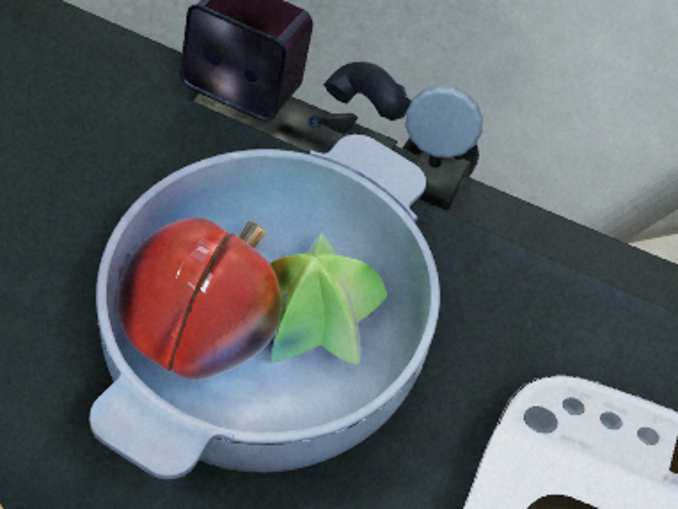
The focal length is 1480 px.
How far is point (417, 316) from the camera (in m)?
0.55
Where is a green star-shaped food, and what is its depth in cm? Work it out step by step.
Location: (316, 302)
Opposite edges: (325, 348), (330, 239)
Apparent span = sqrt((330 - 325)**2 + (348 - 239)**2) = 109 px
True span ~ 4.3 cm
Distance from the camera = focal length * true span / apparent span = 1480 * 4.3 / 109 = 58.4 cm
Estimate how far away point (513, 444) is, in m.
0.52
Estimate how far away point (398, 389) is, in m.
0.51
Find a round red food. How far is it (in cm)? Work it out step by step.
Location: (181, 291)
Opposite edges: (119, 318), (276, 277)
Apparent span = sqrt((276 - 119)**2 + (318 - 277)**2) = 162 px
True span ~ 5.5 cm
Distance from the camera = focal length * true span / apparent span = 1480 * 5.5 / 162 = 50.2 cm
